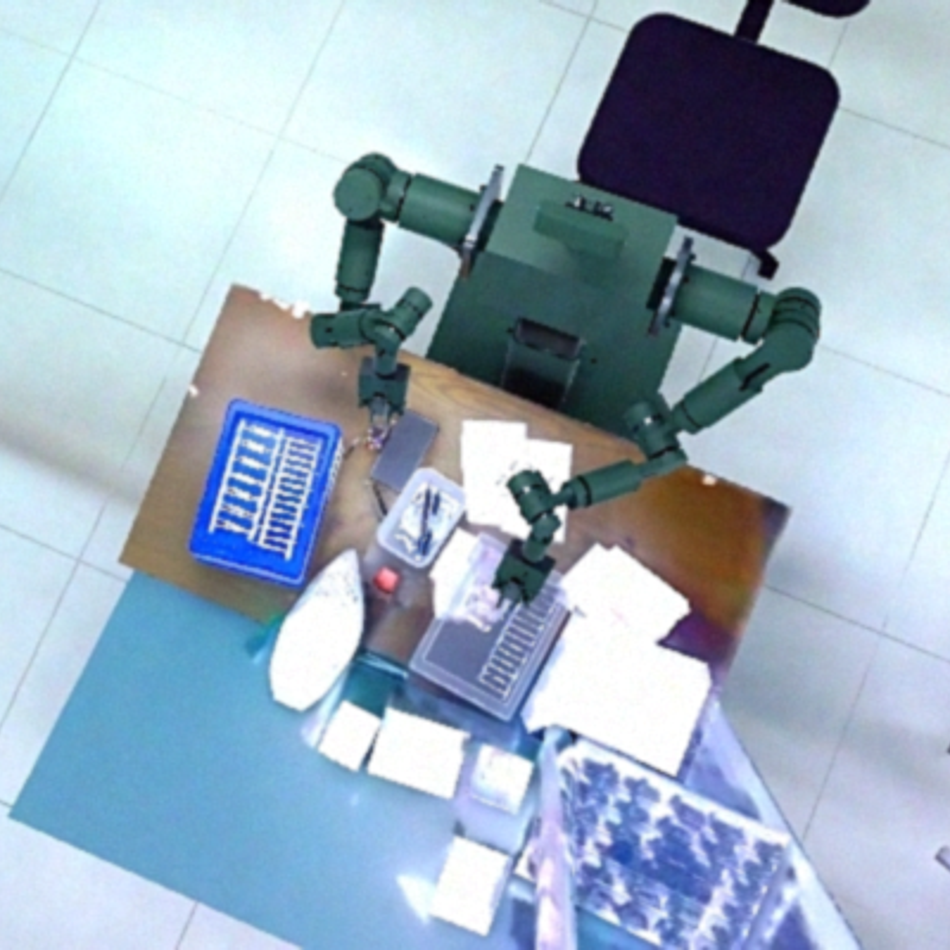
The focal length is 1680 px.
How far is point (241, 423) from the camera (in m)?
3.335
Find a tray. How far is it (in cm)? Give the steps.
Pixel: (704, 863)
Edges: (574, 817), (757, 907)
Size in the image = √((757 − 574)² + (907 − 817)²) = 204 px
Physical size ≈ 37.8 cm
Distance = focal length × physical size ÷ size in the image = 1680 × 37.8 ÷ 204 = 311.3 cm
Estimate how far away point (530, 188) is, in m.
2.985
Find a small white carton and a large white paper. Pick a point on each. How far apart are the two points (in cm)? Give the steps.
Small white carton: pixel (352, 725), depth ≈ 328.4 cm
Large white paper: pixel (580, 697), depth ≈ 332.6 cm
Offset in the image plane ≈ 45.7 cm
Depth offset = 332.6 − 328.4 = 4.2 cm
Distance = √(offset in the image plane² + depth offset²) = √(45.7² + 4.2²) = 45.9 cm
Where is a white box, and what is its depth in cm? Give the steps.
Pixel: (466, 863)
Edges: (457, 923), (484, 847)
Size in the image = √((484 − 457)² + (923 − 847)²) = 81 px
Physical size ≈ 15.1 cm
Distance = focal length × physical size ÷ size in the image = 1680 × 15.1 ÷ 81 = 313.2 cm
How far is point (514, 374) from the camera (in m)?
3.632
